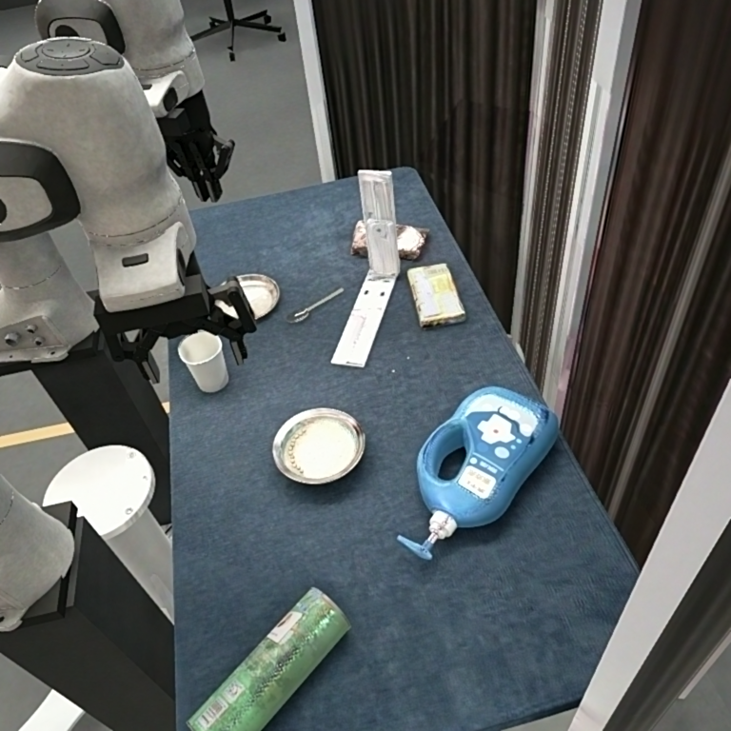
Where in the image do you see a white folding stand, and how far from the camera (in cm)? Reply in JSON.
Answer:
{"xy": [384, 244], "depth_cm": 120.3}

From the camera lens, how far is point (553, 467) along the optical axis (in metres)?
0.935

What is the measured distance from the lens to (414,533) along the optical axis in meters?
0.887

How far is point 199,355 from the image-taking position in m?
1.113

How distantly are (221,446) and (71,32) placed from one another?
597 millimetres

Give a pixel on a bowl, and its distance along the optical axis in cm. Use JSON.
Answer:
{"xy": [299, 424], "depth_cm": 99.5}

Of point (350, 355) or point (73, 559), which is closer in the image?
point (73, 559)

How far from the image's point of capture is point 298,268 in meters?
1.312

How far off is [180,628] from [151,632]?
366 millimetres

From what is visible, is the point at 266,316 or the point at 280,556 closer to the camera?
the point at 280,556

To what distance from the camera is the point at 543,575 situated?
2.718ft

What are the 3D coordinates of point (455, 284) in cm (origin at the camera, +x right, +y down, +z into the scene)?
(17.1, -15.4, 123.0)

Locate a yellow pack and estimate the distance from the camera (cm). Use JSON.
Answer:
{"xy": [432, 282], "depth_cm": 120.9}

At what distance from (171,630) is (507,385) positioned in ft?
2.613

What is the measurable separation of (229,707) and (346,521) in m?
0.286

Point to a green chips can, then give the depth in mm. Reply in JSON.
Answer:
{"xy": [298, 648], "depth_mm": 737}

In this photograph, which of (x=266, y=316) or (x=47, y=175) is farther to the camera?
(x=266, y=316)

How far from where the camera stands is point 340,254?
52.34 inches

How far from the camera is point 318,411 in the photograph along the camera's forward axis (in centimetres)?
100.1

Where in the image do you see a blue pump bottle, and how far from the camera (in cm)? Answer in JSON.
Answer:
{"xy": [493, 419], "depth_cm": 92.4}

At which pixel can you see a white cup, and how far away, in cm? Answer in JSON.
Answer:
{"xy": [207, 368], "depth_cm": 105.4}

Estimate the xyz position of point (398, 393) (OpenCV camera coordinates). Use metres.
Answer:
(0.054, 0.046, 1.060)

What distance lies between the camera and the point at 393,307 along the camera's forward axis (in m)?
1.202
